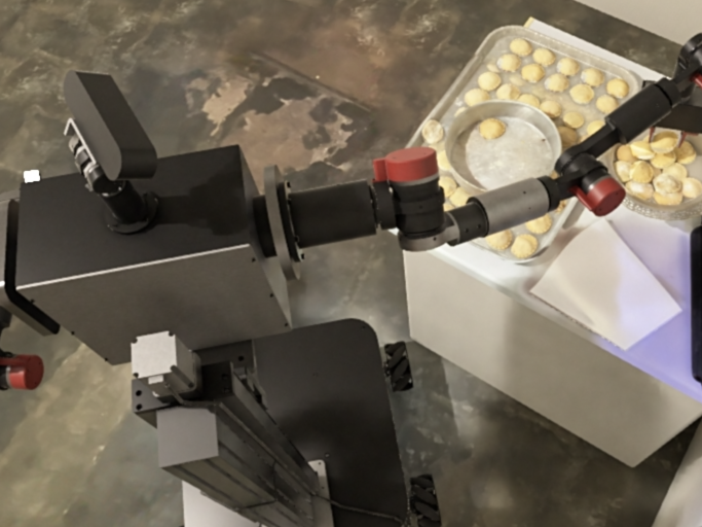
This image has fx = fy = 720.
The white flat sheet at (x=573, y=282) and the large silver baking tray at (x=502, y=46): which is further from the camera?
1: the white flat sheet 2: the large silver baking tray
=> 2
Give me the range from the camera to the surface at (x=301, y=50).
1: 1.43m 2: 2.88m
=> 2
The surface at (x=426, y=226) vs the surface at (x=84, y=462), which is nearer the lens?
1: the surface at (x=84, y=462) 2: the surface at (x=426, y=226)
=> 2
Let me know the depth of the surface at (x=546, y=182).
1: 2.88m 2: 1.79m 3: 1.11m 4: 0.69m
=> 3
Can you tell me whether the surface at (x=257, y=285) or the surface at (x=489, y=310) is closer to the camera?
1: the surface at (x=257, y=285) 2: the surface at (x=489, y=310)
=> 1
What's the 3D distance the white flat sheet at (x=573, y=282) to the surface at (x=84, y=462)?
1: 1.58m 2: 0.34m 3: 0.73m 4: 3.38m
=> 1
